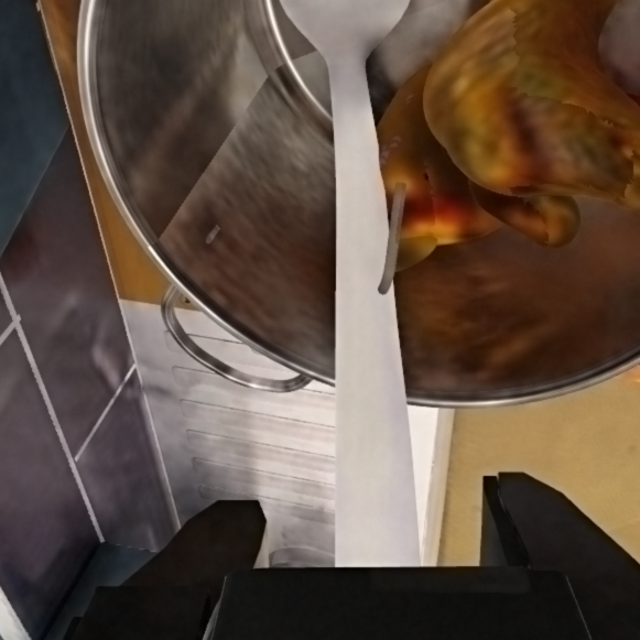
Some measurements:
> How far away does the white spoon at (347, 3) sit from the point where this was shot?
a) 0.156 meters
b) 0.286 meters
a
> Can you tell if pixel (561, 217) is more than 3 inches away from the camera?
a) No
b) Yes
b
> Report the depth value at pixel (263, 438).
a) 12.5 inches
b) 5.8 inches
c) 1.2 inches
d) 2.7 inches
a
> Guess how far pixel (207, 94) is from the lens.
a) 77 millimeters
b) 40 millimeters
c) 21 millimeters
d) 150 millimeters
d
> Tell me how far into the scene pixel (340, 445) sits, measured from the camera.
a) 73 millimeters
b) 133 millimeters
b
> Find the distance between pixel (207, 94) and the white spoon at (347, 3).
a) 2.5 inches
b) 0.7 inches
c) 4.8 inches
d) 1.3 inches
d
